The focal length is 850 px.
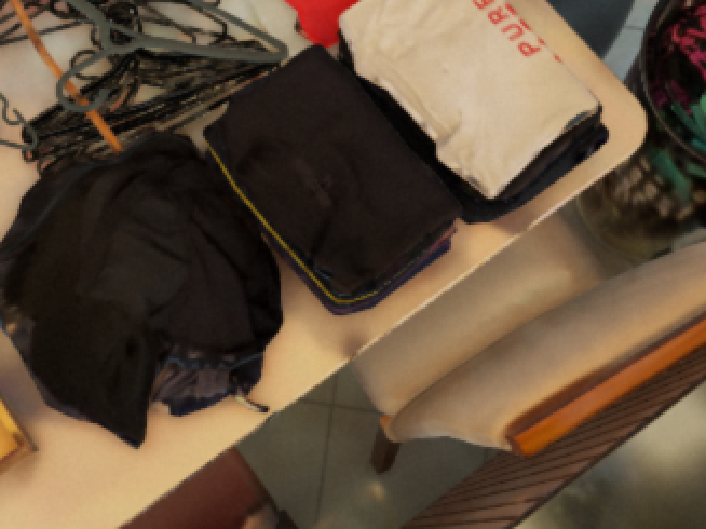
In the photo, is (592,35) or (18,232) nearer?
(18,232)

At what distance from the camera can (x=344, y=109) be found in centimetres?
102.9

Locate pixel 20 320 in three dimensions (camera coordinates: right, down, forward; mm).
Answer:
(-411, 68, 1013)

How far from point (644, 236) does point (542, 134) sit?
2.926ft

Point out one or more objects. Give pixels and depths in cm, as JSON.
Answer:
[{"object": "beige upholstered chair", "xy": [493, 383], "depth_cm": 99.9}]

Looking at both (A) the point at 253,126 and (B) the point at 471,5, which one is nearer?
(A) the point at 253,126

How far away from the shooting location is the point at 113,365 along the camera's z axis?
100.0cm

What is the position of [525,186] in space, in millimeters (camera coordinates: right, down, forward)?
(203, -92, 1067)

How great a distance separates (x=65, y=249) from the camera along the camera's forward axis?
3.255 ft

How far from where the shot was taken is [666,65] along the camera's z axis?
1.498 m

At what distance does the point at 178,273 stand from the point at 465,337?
1.906 ft

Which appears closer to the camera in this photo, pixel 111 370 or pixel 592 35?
pixel 111 370

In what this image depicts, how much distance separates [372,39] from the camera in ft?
3.521

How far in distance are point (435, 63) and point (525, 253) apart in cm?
49.2

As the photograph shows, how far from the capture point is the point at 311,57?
1045mm

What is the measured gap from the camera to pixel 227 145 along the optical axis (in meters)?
1.006

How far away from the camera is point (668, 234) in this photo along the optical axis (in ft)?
5.922

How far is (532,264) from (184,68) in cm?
65.2
